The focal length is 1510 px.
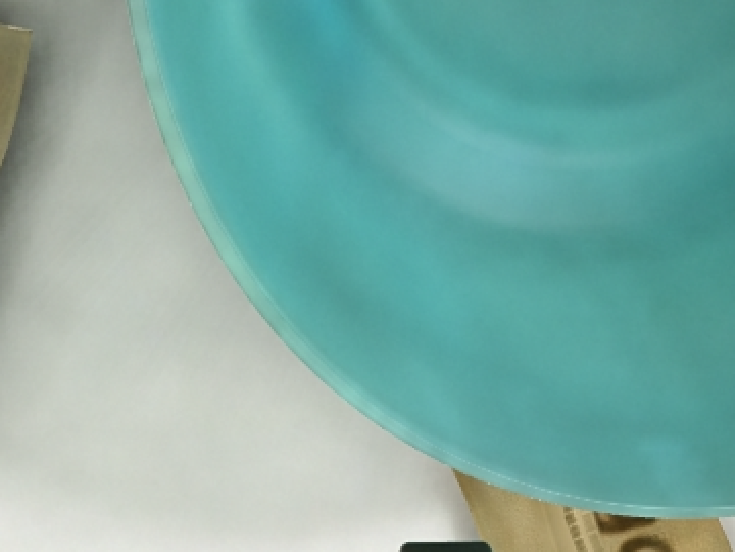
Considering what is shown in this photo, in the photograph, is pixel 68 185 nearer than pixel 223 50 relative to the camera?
No

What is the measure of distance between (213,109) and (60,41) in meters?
0.044

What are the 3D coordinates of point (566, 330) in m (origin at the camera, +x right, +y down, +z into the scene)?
(0.031, 0.009, 0.242)

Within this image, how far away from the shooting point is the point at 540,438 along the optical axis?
21.6cm

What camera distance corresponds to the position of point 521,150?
25.6 centimetres

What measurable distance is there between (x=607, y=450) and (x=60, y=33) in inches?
4.14

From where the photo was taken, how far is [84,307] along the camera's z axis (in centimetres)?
25.3

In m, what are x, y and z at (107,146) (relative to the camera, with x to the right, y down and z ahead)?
(-0.042, -0.021, 0.244)

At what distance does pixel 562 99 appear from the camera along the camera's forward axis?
0.840 ft

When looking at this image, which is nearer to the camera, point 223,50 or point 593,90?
point 223,50

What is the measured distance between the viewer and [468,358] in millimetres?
226

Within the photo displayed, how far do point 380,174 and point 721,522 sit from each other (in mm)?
108

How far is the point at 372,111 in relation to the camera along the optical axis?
24.4 cm

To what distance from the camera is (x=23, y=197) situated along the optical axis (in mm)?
244

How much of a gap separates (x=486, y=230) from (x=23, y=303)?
78mm

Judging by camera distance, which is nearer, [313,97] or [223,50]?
[223,50]

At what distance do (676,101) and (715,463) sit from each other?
0.069 metres

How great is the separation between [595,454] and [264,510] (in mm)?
78

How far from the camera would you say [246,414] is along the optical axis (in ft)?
0.874

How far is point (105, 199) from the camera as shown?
247 millimetres

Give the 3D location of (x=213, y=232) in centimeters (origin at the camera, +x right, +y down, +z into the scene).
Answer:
(-1.8, -0.5, 18.0)
